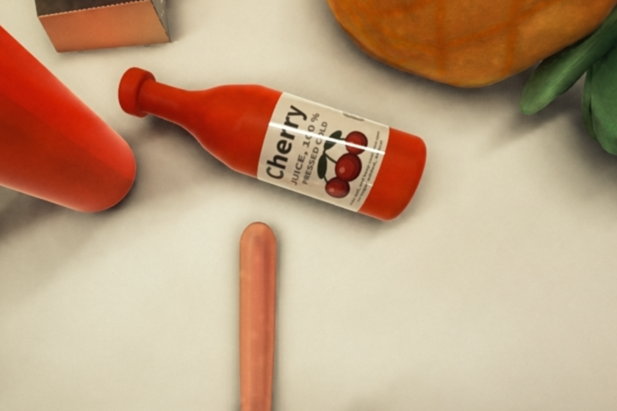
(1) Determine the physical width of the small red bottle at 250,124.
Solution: 30 millimetres or so.
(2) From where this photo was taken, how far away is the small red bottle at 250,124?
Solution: Close to 115 millimetres.
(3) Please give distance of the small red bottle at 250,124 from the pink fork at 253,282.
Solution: They're about 57 millimetres apart.
